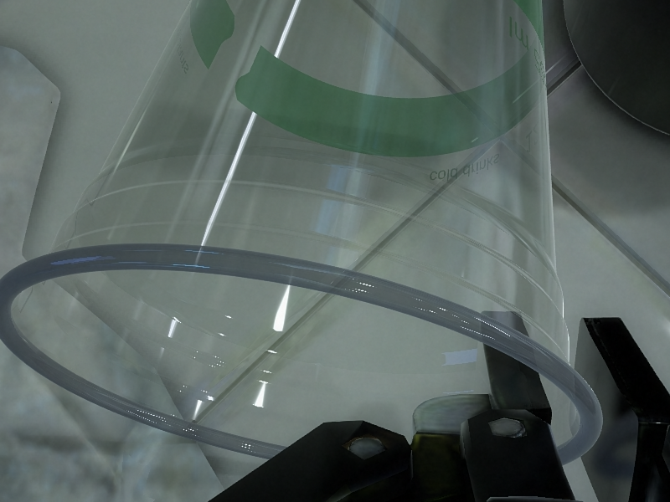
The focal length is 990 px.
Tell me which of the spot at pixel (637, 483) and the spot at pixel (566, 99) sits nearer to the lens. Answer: the spot at pixel (637, 483)
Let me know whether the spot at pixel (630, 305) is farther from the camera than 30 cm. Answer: no
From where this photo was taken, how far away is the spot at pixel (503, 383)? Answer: approximately 14.2 cm
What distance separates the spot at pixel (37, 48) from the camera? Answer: approximately 23.7 cm
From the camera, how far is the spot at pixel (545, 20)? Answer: approximately 23.3 cm
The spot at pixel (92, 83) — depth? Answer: approximately 23.4 cm
